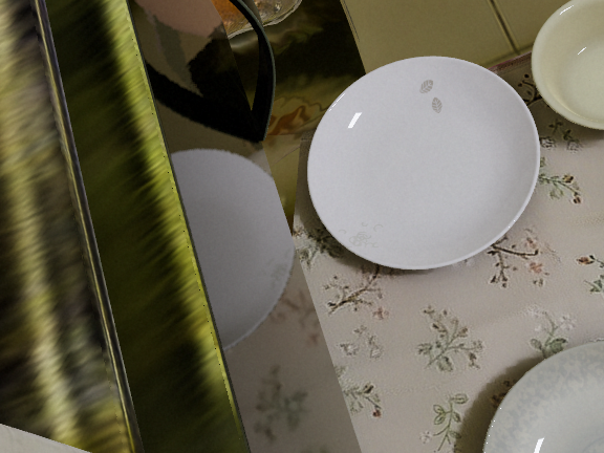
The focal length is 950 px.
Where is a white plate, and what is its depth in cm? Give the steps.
Pixel: (381, 145)
Edges: (307, 163), (539, 163)
Apparent span = 539 - 307 = 232 px
Actual span: about 16.8 cm
Distance from the camera = focal length * actual span / apparent span = 950 * 16.8 / 232 = 68.8 cm
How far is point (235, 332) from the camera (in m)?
0.352
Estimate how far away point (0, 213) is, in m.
0.347
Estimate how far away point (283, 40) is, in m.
0.905
